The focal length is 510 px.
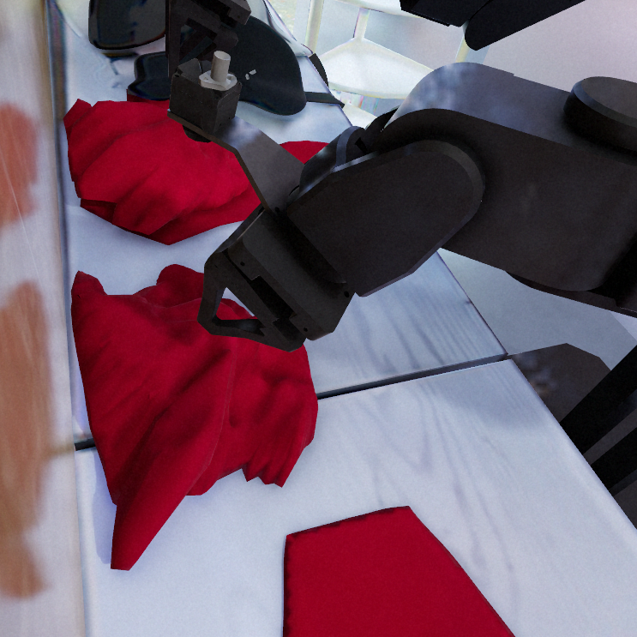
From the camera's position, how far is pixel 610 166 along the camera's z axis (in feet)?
0.573

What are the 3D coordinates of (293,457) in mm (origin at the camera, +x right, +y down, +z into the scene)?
(-18, 101, 370)

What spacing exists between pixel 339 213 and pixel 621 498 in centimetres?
109.7

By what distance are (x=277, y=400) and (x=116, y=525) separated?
0.455 ft

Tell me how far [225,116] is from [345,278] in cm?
10.1

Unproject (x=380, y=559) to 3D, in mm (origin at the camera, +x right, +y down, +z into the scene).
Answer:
(43, 167, 354)

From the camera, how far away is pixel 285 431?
0.379 m

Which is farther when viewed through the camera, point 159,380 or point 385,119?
point 159,380

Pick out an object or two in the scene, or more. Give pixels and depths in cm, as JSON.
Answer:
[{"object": "crumpled red cloth", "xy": [242, 416], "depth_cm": 39.2}]

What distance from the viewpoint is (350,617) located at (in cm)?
32.6

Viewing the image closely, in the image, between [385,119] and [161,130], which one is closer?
[385,119]

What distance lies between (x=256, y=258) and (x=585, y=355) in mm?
1286

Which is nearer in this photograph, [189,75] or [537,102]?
[537,102]

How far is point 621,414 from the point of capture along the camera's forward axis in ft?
3.086

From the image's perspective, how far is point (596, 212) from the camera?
18.6 cm

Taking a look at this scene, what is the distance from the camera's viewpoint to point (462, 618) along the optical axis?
33.8 cm

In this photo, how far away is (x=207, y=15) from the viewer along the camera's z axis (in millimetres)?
472

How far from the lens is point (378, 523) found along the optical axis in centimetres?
37.1
